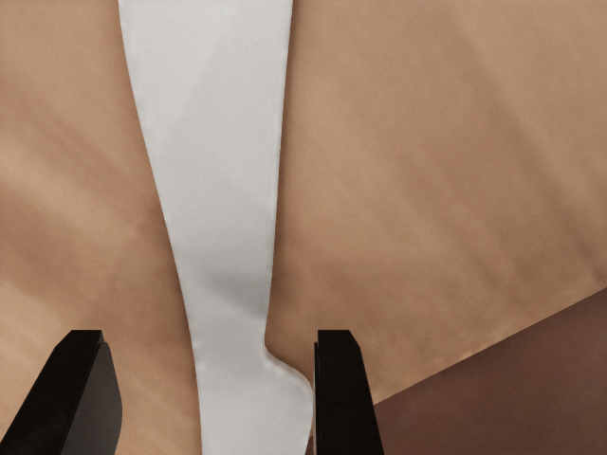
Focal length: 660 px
lateral offset of the point at column 33, row 231 from the gripper fingers? Round it.
left 3 centimeters
Measure how far the point at column 14, row 34 is from the gripper's fingertips. Round it.
approximately 7 centimeters
depth from camera for the point at column 199, row 425
Round it.
approximately 16 centimeters
